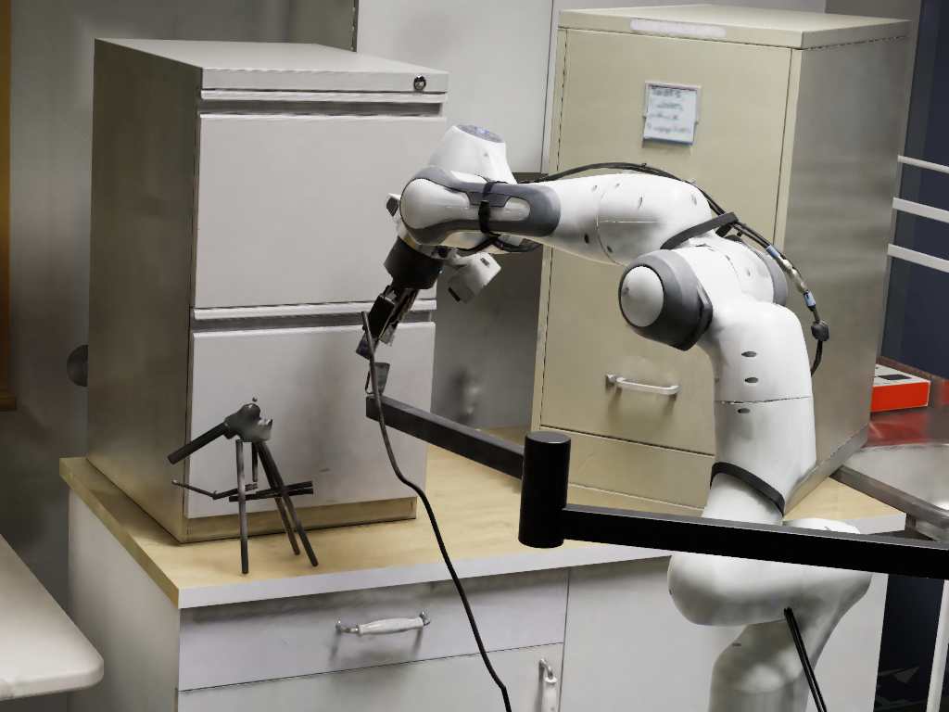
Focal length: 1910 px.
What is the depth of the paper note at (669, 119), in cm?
288.4
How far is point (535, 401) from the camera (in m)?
3.03
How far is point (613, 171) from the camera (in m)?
2.90
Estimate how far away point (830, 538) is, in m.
1.53
